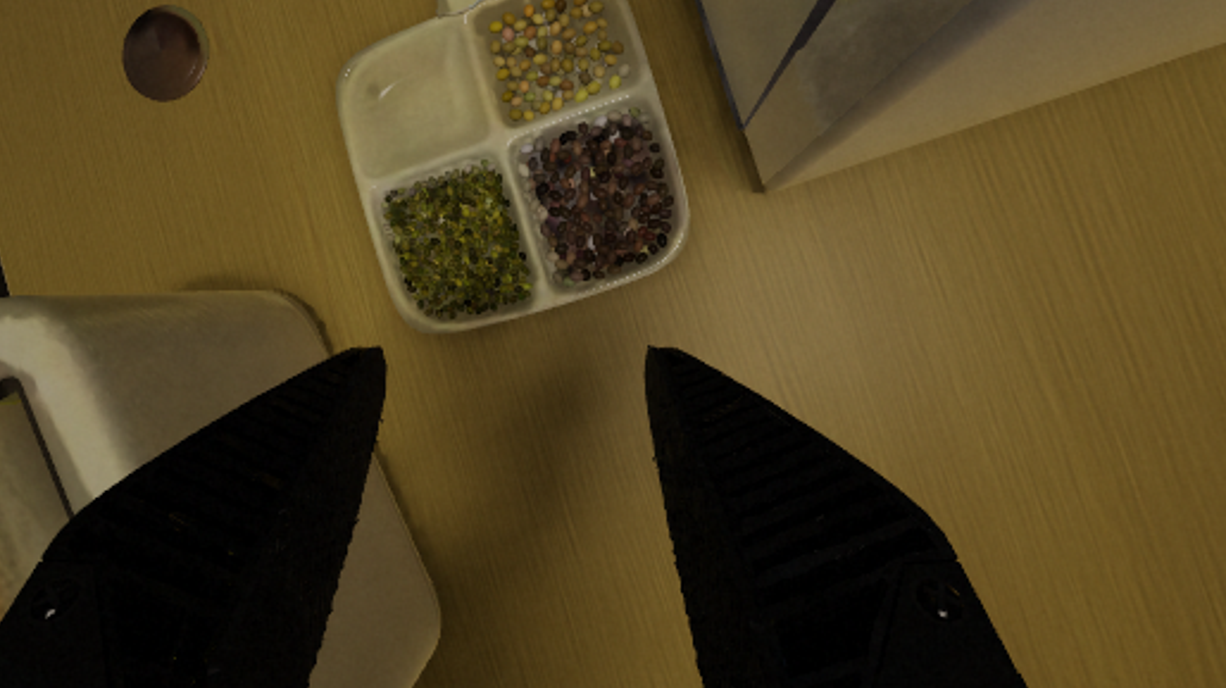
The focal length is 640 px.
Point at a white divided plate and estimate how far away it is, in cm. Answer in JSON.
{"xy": [410, 96], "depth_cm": 36.2}
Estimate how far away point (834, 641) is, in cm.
7.2
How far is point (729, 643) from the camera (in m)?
0.07
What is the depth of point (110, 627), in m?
0.07
